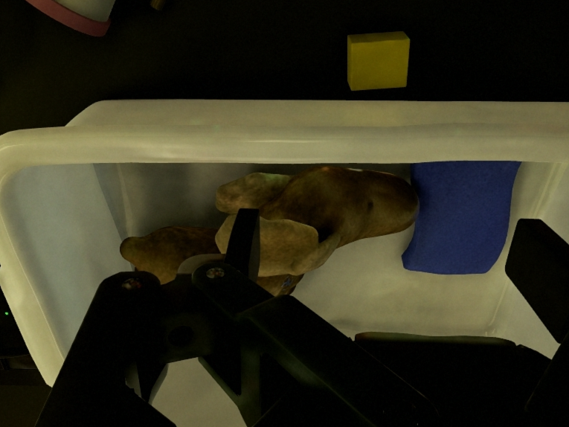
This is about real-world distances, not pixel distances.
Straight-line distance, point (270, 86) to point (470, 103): 4.7 inches.
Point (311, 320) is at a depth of 3.6 inches.
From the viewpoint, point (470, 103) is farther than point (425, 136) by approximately 3.1 inches.
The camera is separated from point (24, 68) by 11.0 inches.
